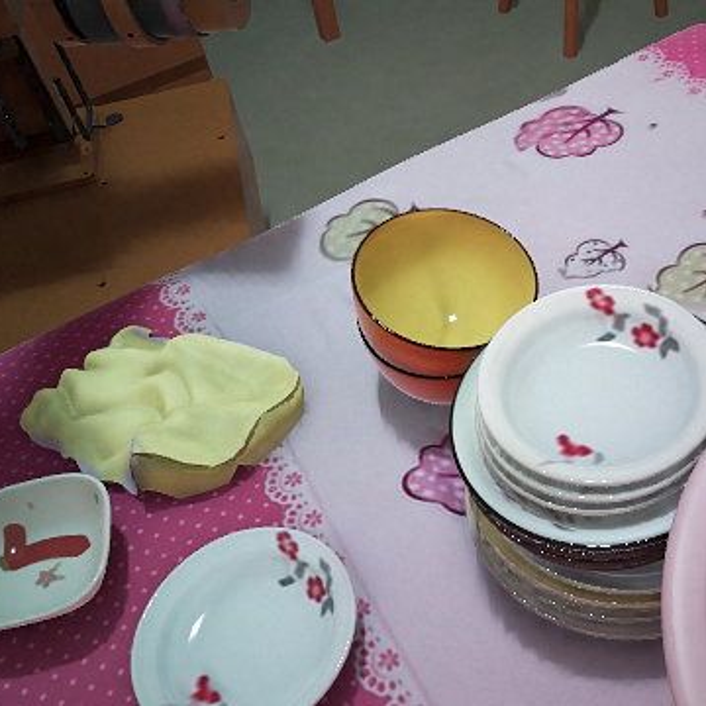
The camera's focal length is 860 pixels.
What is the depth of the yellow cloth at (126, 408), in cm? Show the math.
Real size ≈ 20.6 cm
Edge pixels: (33, 397), (291, 429)
Apparent size = sqrt((291 - 33)^2 + (429 - 397)^2) = 260 px
Distance = focal length * real size / apparent size = 860 * 20.6 / 260 = 68.1 cm
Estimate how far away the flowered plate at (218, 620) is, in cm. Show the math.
Real size ≈ 13.7 cm
Edge pixels: (141, 616), (356, 616)
Apparent size = 356 - 141 = 215 px
Distance = focal length * real size / apparent size = 860 * 13.7 / 215 = 54.8 cm
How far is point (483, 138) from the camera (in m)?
0.829
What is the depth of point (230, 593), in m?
0.548
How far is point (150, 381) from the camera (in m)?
0.643
